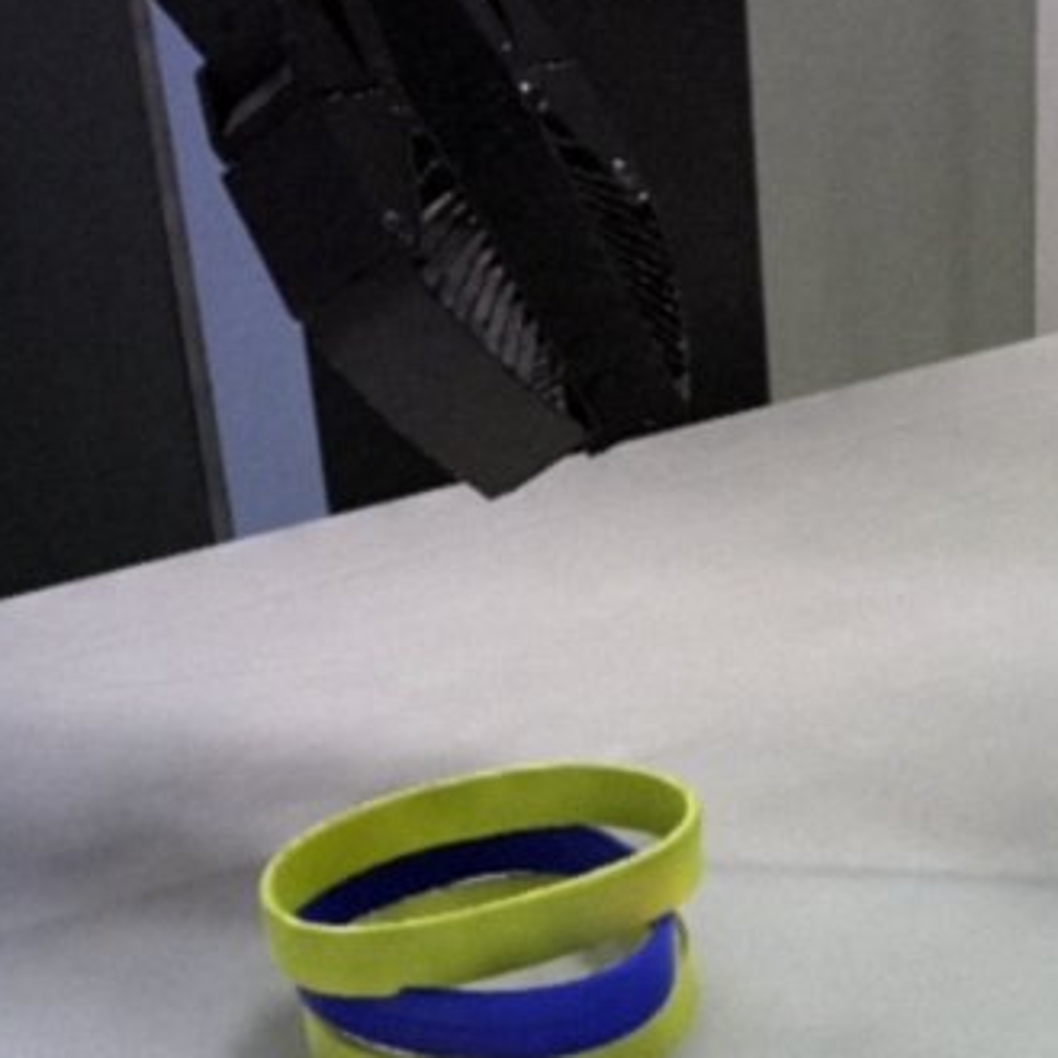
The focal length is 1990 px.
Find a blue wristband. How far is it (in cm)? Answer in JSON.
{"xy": [419, 1014], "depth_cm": 30.5}
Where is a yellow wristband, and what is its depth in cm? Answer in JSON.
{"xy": [303, 950], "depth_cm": 30.9}
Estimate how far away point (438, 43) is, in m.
0.380
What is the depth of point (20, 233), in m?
1.576
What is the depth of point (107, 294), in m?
1.625
